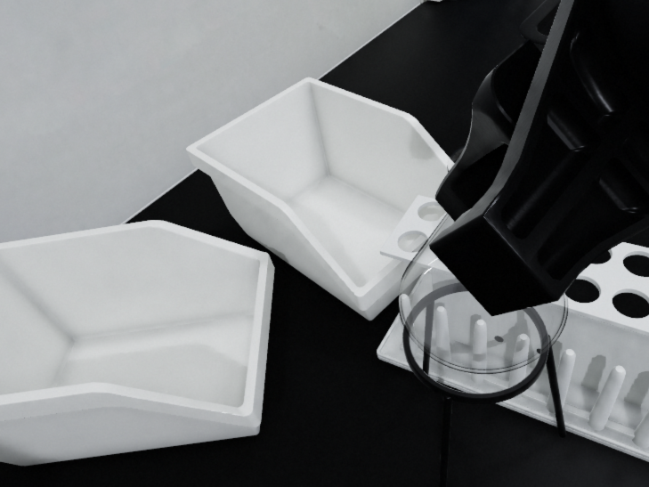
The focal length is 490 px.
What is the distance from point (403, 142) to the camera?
18.18 inches

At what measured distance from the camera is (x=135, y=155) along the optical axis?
1.960 ft

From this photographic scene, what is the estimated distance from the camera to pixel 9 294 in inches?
17.10

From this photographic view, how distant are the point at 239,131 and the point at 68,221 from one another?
22.0 cm

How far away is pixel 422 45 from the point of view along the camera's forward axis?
0.801 meters

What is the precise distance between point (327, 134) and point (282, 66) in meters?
0.222

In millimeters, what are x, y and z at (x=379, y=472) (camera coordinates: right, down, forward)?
(40, 162, 342)

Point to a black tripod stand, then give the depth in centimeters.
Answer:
(514, 393), 23.6 centimeters

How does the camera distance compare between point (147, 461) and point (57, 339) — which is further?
point (57, 339)

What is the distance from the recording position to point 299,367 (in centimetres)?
41.9

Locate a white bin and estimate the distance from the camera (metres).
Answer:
(141,311), 0.466 metres

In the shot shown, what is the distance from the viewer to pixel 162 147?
2.034 feet

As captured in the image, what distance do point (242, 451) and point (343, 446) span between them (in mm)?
77

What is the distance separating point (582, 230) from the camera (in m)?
0.091

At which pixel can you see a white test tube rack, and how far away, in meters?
[648, 385], 0.305 meters

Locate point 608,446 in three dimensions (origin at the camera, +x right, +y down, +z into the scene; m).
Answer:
(0.196, 0.140, 0.316)

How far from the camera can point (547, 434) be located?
0.333m

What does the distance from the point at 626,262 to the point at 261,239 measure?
1.152ft

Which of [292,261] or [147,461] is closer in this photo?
[147,461]

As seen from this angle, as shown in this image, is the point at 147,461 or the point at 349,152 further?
the point at 349,152
